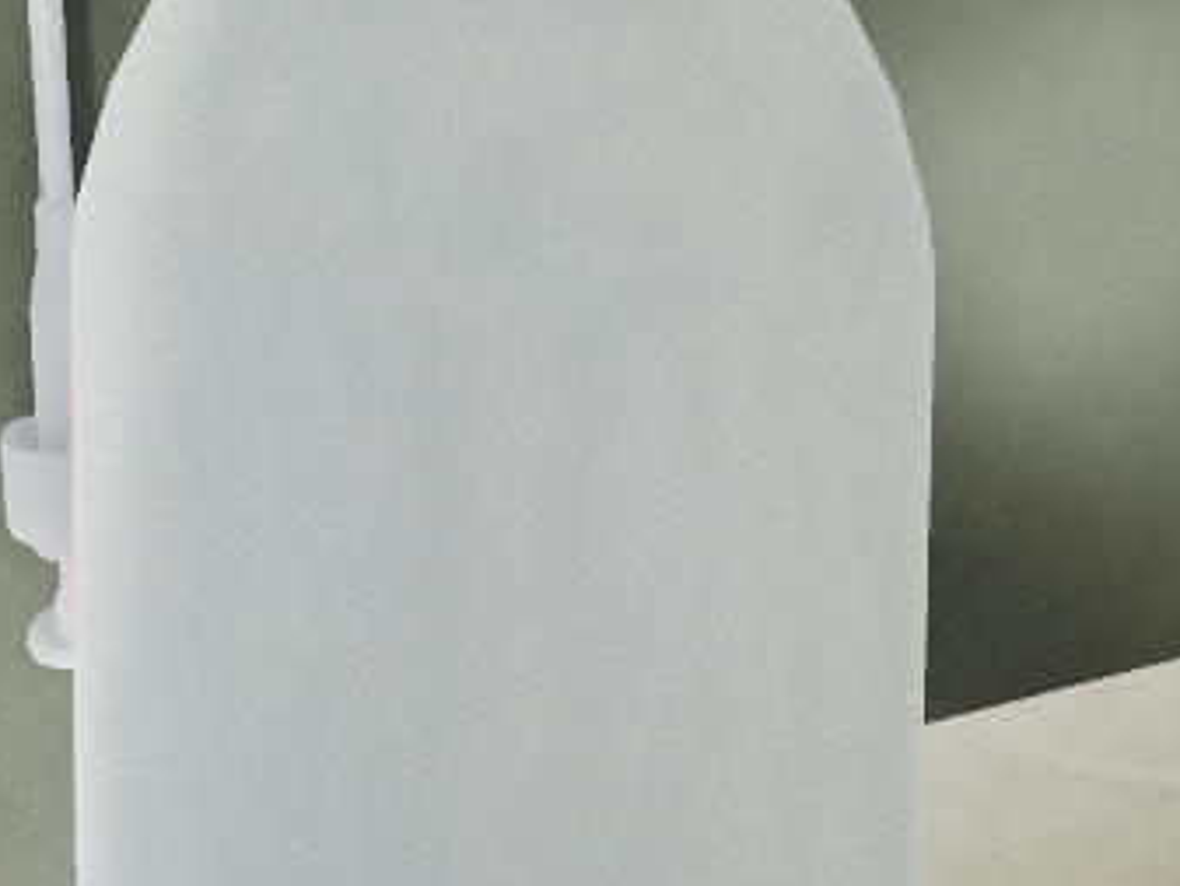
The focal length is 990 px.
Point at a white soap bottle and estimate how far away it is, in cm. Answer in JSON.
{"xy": [639, 772], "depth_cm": 3.8}
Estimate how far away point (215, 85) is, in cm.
4.1
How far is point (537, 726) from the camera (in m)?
0.038
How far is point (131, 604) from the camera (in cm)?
4.3
